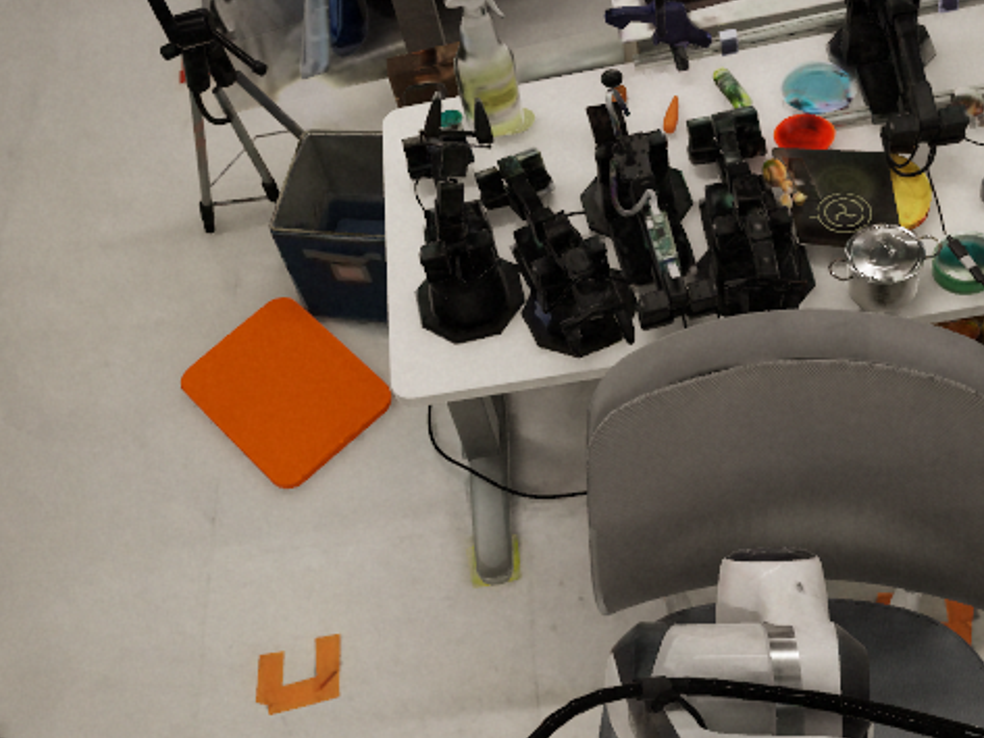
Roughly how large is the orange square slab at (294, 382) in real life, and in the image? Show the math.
True size ~ 31.3 cm
Endpoints: (233, 441), (339, 339)
Size in pixels = sqrt((339 - 233)**2 + (441 - 339)**2) = 147 px
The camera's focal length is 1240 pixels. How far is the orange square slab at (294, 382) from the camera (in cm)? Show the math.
Distance = focal length * true size / size in pixels = 1240 * 31.3 / 147 = 264.0 cm
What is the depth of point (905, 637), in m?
1.516
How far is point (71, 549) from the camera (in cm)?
251.2
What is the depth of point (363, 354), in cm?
263.7
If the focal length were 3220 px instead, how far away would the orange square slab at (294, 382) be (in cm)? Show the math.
Distance = focal length * true size / size in pixels = 3220 * 31.3 / 147 = 685.6 cm
